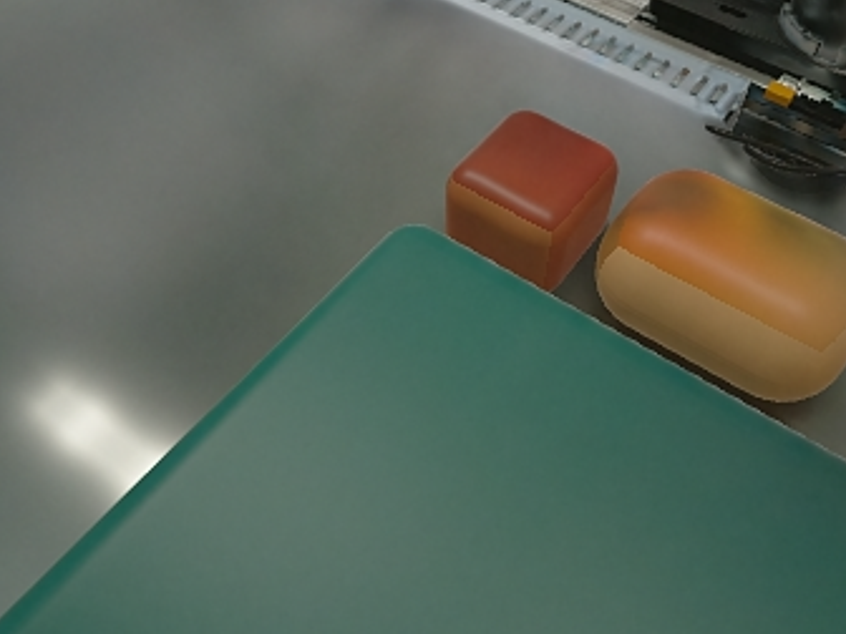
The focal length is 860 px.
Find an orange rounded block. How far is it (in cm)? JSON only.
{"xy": [738, 250], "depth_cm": 30.3}
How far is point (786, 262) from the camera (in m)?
0.301
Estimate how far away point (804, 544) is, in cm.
16.5
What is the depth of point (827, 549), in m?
0.164
